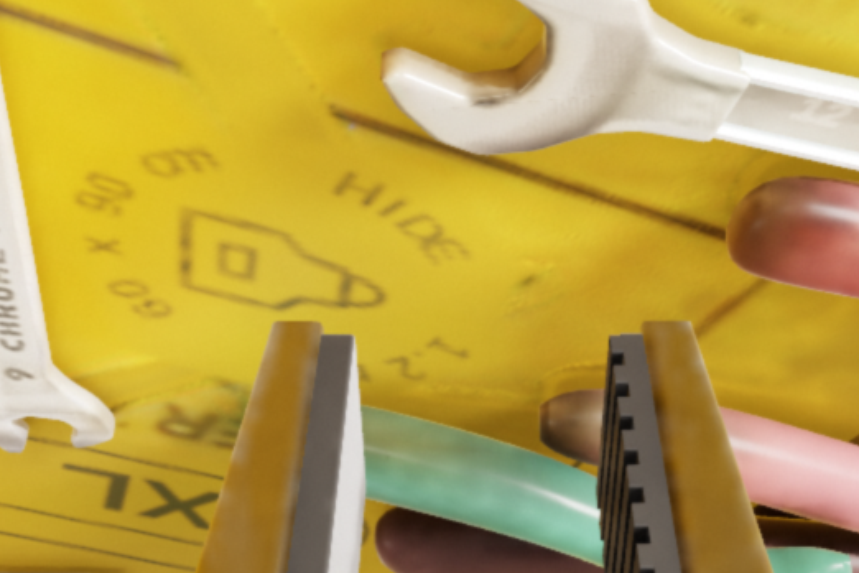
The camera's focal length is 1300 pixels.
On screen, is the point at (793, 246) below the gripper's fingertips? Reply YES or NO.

NO

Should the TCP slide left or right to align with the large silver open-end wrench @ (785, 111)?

right

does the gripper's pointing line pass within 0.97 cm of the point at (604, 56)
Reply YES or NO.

NO

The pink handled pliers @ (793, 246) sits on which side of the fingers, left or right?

right

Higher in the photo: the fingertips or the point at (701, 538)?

the fingertips

